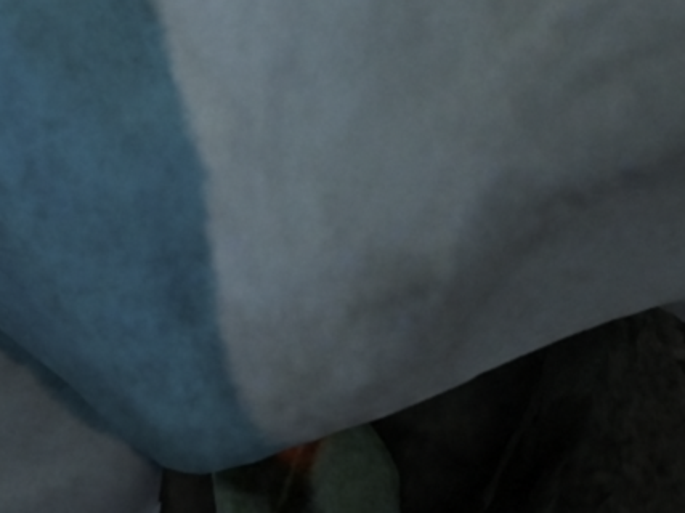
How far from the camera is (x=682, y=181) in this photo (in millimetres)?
121

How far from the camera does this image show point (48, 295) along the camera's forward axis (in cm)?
12.7

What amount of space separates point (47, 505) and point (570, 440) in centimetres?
10.4

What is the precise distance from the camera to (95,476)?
8.49 inches

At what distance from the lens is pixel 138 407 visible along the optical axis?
130 millimetres

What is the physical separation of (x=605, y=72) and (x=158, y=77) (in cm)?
5.7

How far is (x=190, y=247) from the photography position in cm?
12.5

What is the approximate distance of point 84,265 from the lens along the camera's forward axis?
4.90 inches

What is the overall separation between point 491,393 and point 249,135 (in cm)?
12.1

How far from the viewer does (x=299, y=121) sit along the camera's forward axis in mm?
119

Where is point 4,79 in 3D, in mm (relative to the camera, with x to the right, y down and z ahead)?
(-40, -21, 117)

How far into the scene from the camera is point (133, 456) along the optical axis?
0.221m

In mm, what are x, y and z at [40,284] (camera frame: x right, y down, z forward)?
(-38, 4, 126)

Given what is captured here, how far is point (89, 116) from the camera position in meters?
0.120

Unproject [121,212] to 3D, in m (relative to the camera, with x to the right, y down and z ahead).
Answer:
(-0.027, -0.005, 0.123)
